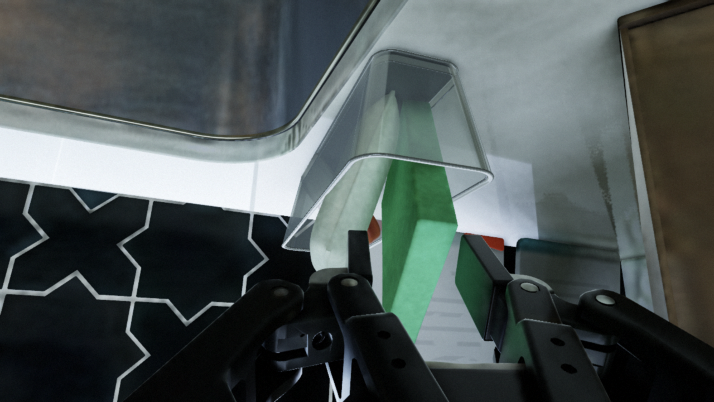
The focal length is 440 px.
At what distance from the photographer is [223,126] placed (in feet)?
1.247

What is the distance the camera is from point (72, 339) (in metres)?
0.414

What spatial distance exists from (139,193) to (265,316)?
414 millimetres

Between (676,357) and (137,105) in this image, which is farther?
(137,105)

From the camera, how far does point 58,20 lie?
349mm

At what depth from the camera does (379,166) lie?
0.790 ft

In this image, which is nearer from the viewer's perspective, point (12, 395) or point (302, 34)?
point (302, 34)

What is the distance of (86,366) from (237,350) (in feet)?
1.350

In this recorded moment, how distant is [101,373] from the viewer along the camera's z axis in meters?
0.416

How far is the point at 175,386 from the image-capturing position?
82 mm

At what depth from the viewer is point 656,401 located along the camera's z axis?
10.5 centimetres

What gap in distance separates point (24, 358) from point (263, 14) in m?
0.376

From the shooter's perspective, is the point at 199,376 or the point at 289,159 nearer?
the point at 199,376

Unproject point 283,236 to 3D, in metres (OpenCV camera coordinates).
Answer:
(-0.087, 0.042, 0.522)

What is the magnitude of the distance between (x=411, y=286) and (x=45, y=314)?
0.391 meters

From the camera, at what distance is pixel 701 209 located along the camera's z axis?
15.9cm

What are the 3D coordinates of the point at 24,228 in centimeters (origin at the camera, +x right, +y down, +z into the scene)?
(-31.8, 2.6, 42.2)
